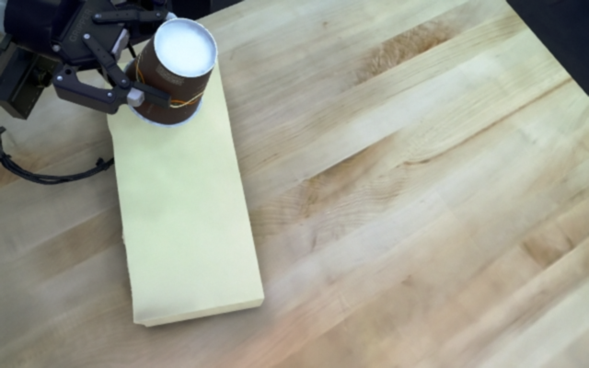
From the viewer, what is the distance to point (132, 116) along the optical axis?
649 millimetres

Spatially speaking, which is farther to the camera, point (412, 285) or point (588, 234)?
point (588, 234)

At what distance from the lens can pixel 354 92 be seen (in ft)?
2.512

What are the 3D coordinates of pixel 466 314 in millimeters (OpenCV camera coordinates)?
(206, 157, 670)

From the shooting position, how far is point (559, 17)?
2.065m

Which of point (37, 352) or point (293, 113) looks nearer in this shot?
point (37, 352)

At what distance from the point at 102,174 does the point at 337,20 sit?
15.53 inches

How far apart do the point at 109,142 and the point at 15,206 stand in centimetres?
12.9

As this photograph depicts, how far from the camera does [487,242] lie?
710 mm

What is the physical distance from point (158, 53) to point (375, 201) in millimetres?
332

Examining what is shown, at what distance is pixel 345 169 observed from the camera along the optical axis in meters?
0.719

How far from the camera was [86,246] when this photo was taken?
2.081 ft

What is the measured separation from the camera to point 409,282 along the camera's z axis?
674mm

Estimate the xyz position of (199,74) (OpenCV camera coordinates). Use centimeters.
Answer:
(-9.0, -10.4, 52.9)

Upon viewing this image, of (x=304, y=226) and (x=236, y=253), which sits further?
(x=304, y=226)

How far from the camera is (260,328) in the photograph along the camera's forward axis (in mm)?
628

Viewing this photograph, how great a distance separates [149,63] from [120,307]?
27.1cm
